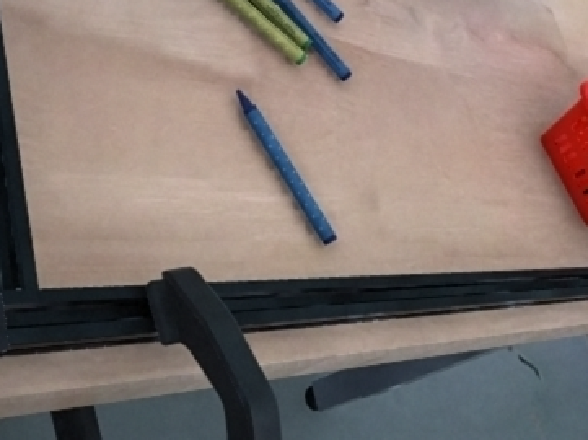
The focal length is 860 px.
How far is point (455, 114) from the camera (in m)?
0.59
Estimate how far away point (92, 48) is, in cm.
39.3
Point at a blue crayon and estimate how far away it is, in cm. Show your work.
Location: (277, 152)
Opposite edges: (237, 89), (331, 242)
Span in the image = √((331 - 237)² + (242 - 89)²) = 180 px
Real span ≈ 9.2 cm
Depth = focal length · real span / span in the image = 860 · 9.2 / 180 = 44.0 cm
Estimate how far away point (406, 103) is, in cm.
55.2
